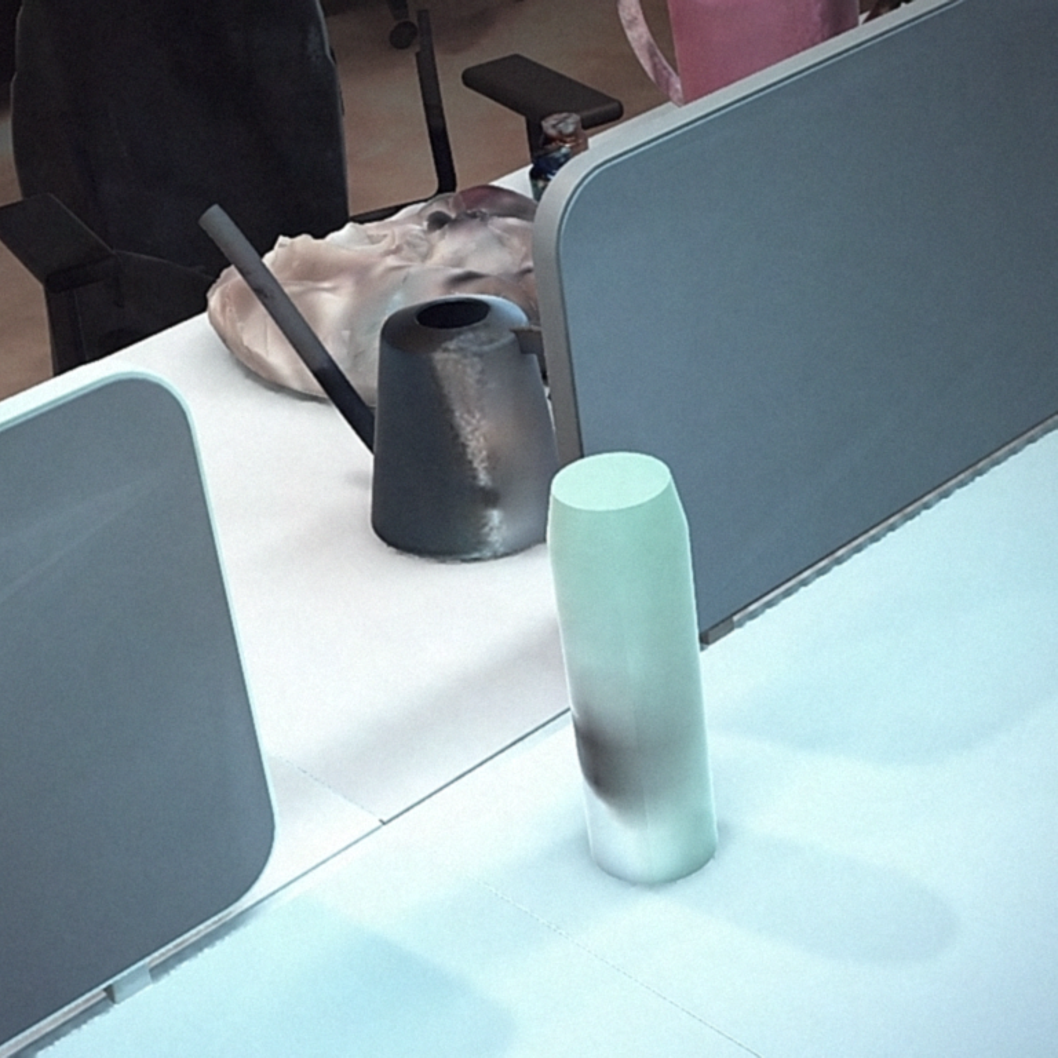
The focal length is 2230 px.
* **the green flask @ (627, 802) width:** 7 centimetres
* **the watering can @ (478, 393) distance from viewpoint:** 148 centimetres
